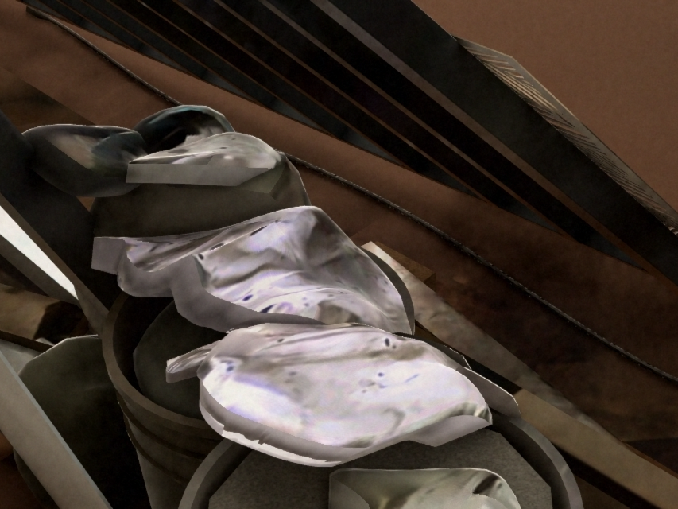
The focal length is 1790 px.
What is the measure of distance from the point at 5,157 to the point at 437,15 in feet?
3.90

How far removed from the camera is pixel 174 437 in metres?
1.62

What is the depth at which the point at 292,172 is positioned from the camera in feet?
5.67

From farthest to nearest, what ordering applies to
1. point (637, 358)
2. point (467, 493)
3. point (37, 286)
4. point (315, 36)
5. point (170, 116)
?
point (37, 286), point (637, 358), point (170, 116), point (315, 36), point (467, 493)

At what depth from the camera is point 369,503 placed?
1.40 meters

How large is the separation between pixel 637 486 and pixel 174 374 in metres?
0.45

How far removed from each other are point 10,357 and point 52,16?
0.89 metres

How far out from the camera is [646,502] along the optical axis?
1642 millimetres

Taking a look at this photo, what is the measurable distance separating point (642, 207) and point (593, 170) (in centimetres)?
13.5

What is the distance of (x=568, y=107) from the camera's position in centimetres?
252.4

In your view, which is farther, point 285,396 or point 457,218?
point 457,218

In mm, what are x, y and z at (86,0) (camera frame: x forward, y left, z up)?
(2287, 322, 323)

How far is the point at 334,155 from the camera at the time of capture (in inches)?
97.21

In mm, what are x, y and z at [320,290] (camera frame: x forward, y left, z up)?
(1582, 16, -32)

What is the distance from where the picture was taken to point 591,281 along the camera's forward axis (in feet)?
7.27

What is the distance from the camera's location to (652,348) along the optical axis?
2109 millimetres

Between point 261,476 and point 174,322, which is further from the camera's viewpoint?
point 174,322

